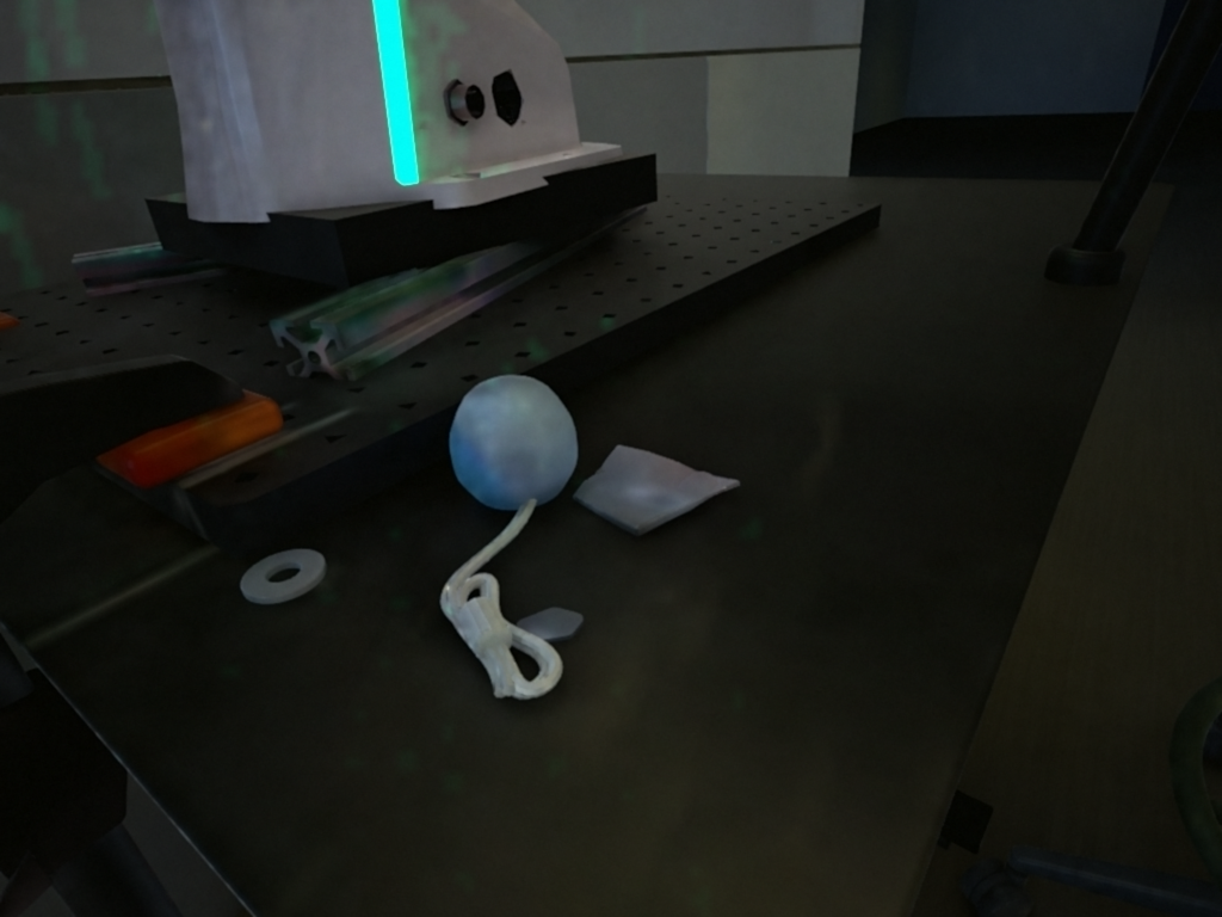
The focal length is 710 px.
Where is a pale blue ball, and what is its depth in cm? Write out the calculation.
Position in the image: (488, 439)
Edge pixels: (513, 374), (513, 509)
Size in pixels = 509 - 374 = 135 px
Physical size ~ 3.5 cm
Depth = focal length * physical size / size in pixels = 710 * 3.5 / 135 = 18.4 cm
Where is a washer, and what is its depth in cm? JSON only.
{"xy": [313, 560], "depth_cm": 17.0}
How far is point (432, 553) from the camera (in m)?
0.174
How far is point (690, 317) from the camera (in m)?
0.310
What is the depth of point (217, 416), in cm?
18.6
